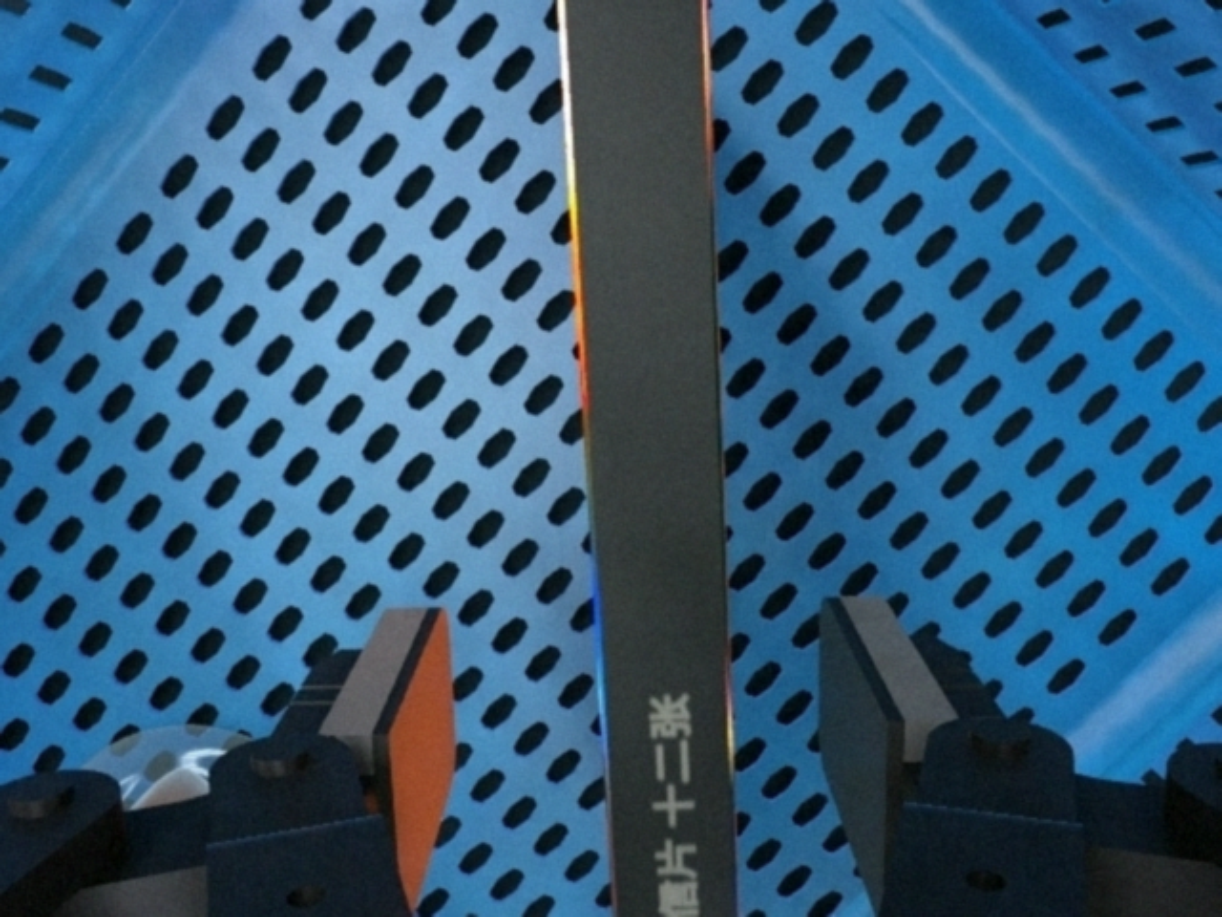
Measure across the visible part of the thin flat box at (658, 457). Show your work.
True size ≈ 1.2 cm
Edges: (584, 460), (723, 455)
Apparent size = √((723 − 584)² + (460 − 455)²) = 139 px
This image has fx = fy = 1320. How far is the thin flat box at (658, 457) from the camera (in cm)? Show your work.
Distance from the camera = focal length × true size / apparent size = 1320 × 1.2 / 139 = 11.4 cm
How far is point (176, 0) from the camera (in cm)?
19.4
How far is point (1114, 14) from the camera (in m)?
0.175
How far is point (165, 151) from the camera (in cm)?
20.5
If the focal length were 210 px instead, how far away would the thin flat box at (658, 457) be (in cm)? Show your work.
Distance from the camera = focal length × true size / apparent size = 210 × 1.2 / 139 = 1.8 cm
